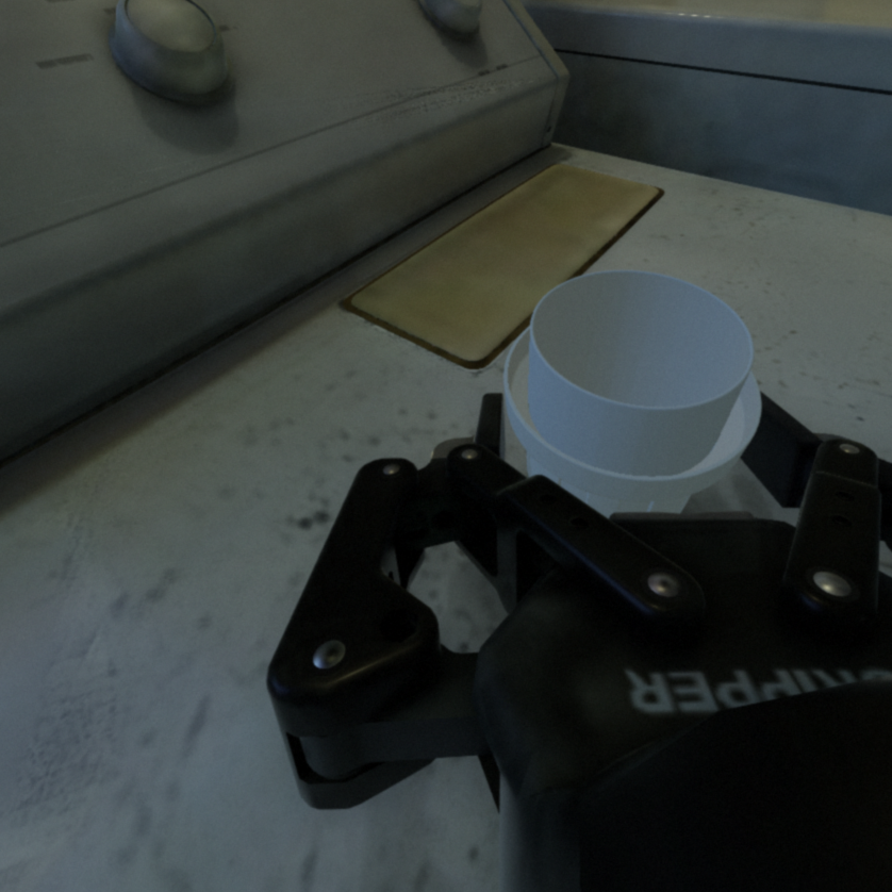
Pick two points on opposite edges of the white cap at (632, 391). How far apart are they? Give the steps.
Physical size ~ 7.4 cm
Endpoints: (522, 332), (743, 450)
Size in the image = sqrt((743 - 522)**2 + (450 - 332)**2) = 251 px
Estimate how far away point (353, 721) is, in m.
0.06
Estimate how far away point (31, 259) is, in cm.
15.4
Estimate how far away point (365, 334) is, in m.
0.22
